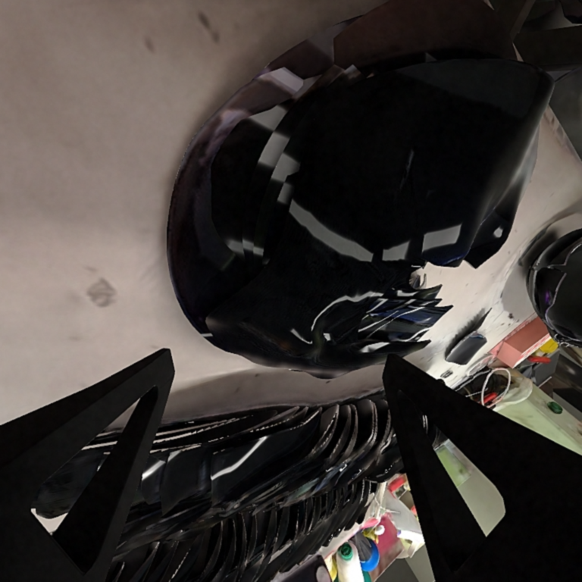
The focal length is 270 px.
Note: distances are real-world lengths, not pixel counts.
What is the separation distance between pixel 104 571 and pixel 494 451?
107 mm

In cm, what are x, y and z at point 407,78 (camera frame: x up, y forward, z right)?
(8.3, 10.5, 4.5)

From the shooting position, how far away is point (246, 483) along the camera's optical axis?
0.738 ft

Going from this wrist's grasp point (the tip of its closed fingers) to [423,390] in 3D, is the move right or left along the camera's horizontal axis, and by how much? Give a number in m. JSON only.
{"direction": "right", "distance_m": 0.046}

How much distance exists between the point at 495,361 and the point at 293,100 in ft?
3.021

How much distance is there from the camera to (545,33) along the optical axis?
749mm

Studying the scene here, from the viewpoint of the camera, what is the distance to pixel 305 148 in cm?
9.9

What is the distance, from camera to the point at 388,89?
10.5 cm

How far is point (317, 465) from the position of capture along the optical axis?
1.013 ft

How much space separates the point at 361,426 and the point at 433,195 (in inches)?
12.90

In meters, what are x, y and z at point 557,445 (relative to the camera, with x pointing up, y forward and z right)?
(-0.033, 0.057, 0.056)

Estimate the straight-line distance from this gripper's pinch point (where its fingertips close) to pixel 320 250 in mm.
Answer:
50

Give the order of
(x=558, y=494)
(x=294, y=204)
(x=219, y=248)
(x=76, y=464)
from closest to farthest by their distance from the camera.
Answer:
(x=558, y=494)
(x=294, y=204)
(x=219, y=248)
(x=76, y=464)

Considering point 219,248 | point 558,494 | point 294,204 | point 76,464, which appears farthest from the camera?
point 76,464

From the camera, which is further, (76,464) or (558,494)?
(76,464)

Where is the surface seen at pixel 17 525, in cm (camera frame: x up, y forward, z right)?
(-4.3, 5.0, -5.1)

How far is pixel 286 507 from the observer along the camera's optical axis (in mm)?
410

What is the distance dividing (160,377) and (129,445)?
0.074 feet

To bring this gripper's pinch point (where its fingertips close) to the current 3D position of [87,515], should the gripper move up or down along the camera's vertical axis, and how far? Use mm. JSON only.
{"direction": "down", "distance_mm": 34}

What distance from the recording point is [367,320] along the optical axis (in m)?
0.177

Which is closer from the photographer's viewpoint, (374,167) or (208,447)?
(374,167)

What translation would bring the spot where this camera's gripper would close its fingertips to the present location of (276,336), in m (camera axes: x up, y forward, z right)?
(0.009, 0.010, -0.002)

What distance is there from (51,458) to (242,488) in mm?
215

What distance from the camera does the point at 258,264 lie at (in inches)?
5.09

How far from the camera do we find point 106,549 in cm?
7.6

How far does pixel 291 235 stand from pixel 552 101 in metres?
1.067
